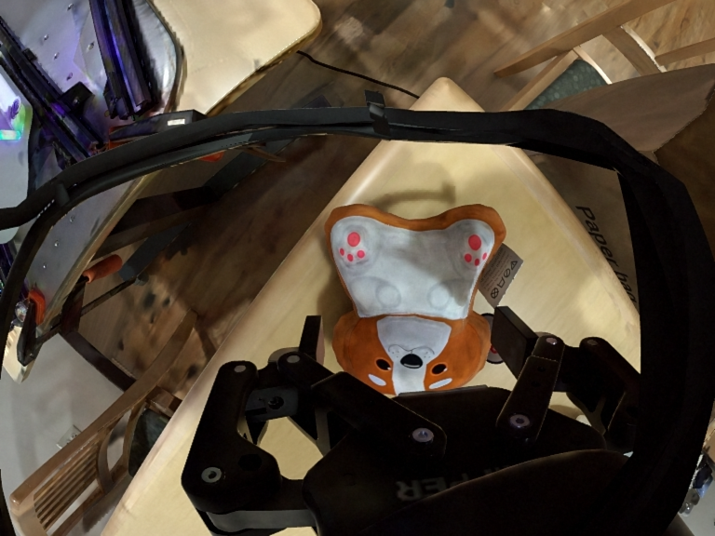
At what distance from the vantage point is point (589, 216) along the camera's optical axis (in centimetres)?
28.6

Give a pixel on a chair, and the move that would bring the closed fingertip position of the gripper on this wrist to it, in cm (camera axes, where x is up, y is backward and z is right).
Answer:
[574, 81], offset (36.5, -27.9, 36.9)

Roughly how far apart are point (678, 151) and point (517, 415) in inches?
16.37

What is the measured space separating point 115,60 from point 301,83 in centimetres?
76.5

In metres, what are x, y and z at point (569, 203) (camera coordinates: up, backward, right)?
(0.069, -0.302, 0.225)

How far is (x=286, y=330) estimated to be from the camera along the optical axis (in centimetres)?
24.5

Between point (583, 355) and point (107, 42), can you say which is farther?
point (107, 42)

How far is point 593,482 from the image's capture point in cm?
3.2

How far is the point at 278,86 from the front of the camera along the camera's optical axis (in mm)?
865

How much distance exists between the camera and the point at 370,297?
18.3 centimetres

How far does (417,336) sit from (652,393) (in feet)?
0.512

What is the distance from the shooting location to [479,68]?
2.786ft

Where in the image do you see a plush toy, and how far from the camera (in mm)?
(409, 263), 174 mm

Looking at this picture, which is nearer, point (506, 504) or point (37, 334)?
point (506, 504)

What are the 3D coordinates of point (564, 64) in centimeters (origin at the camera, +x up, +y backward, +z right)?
(39.2, -47.6, 39.9)

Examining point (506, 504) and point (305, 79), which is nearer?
point (506, 504)

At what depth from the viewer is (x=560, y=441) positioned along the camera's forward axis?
0.069 metres

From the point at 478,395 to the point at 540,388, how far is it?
20 millimetres

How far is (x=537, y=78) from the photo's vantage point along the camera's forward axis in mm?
510
